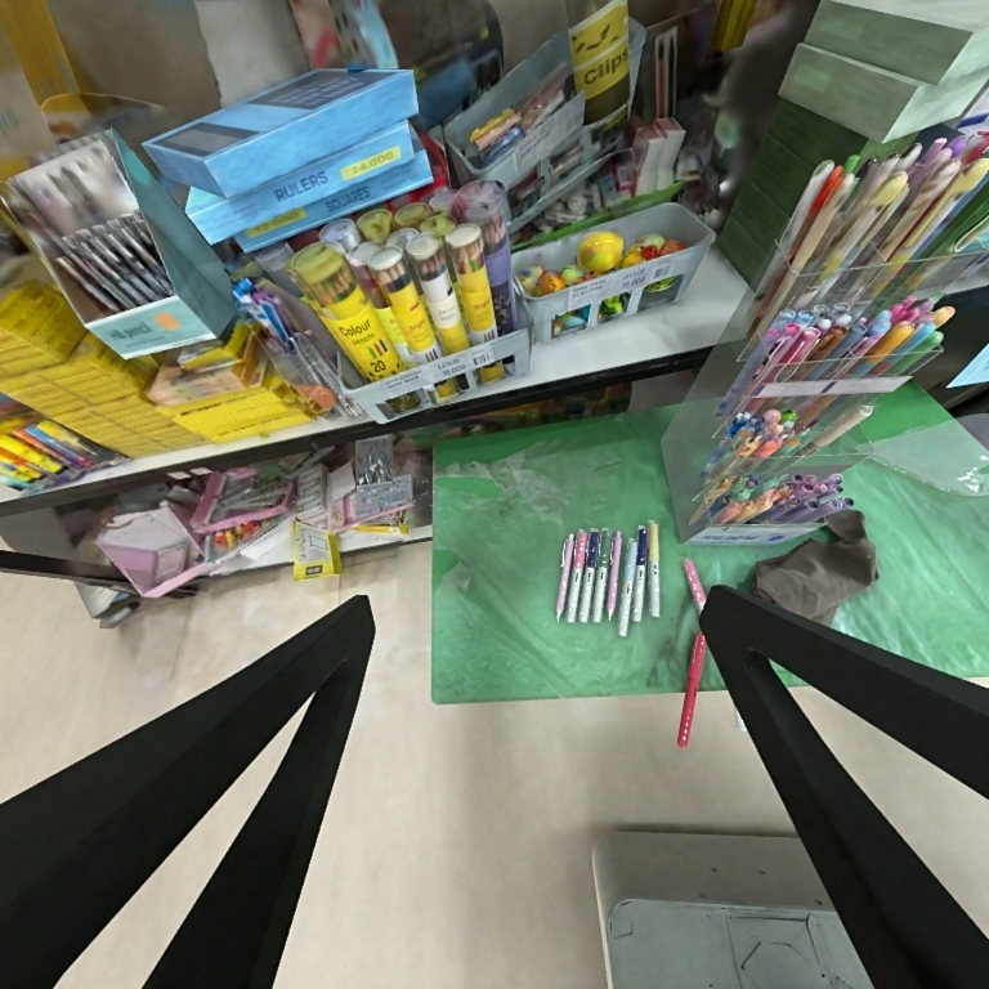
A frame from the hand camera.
**Does the end effector need a leftward or rightward shift to align with the blue box near (305, 126)?**
Left

**How much space is there between your fingertips and the clear plastic pen display stand near (744, 376) in centimetres?**
Approx. 36.9 centimeters

**Gripper needs to face point (917, 236). What's the shift across and up/down in centimetres?**
30.0 centimeters to the right; 13.7 centimeters up

